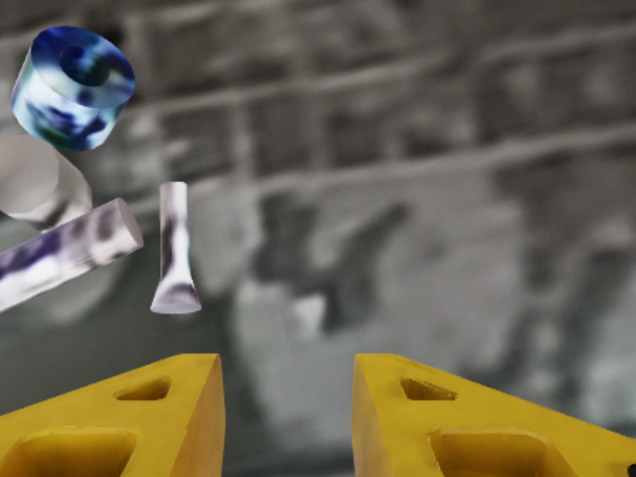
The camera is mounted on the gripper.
(1) Is the short blue hollow cylinder at (53,80) or is the spot at (85,396) the farther one from the camera?
Solution: the short blue hollow cylinder at (53,80)
(2) Is the spot at (132,23) or is the short gray cylinder at (51,202) the farther one from the camera?
Solution: the spot at (132,23)
(3) What distance separates the bolt at (172,209) from the camera in mm?
Solution: 130mm
(4) How far back from the lens is the spot at (598,97) in mm?
Solution: 134mm
